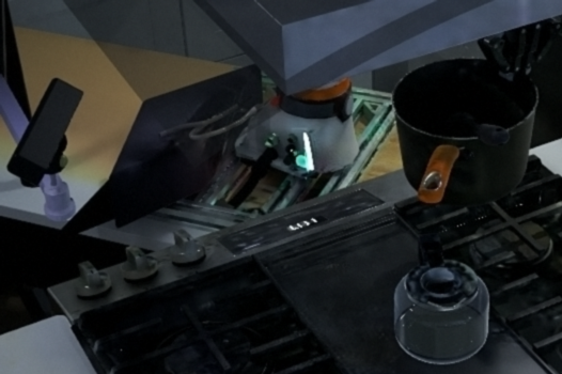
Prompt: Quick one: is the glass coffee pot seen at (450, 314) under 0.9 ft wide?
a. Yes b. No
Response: a

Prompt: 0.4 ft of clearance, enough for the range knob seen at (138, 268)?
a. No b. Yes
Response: b

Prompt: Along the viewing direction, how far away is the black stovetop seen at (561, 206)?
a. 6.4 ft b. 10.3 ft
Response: a

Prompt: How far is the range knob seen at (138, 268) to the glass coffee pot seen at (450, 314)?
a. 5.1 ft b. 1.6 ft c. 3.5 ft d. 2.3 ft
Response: b

